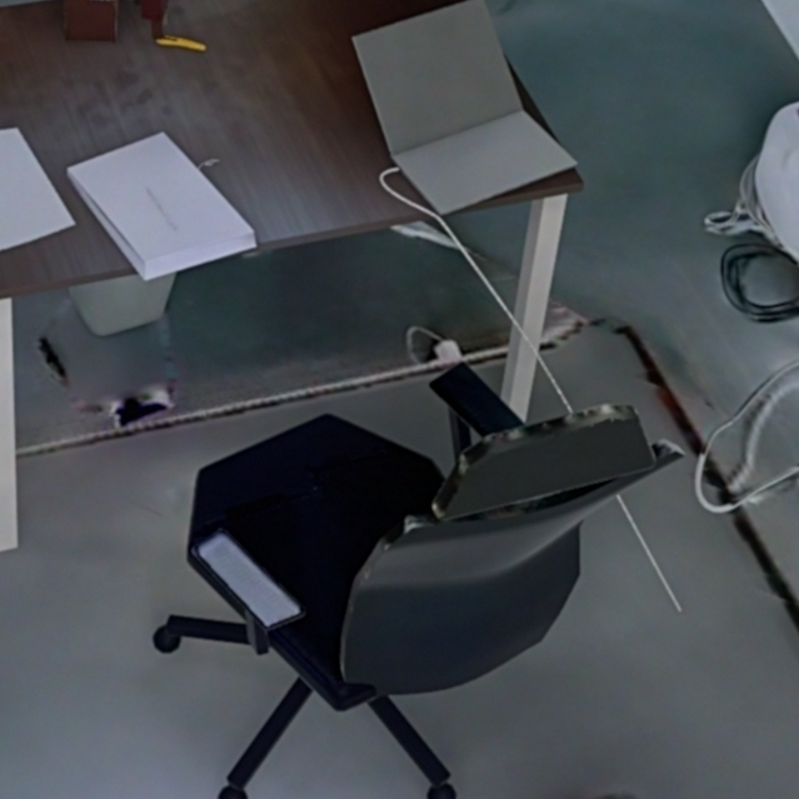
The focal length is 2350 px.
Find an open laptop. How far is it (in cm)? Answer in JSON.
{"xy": [439, 124], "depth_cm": 460.2}
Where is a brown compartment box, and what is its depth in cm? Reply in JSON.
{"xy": [88, 19], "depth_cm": 471.4}
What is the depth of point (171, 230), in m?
4.329
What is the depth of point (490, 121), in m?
4.657
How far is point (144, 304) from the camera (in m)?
5.171
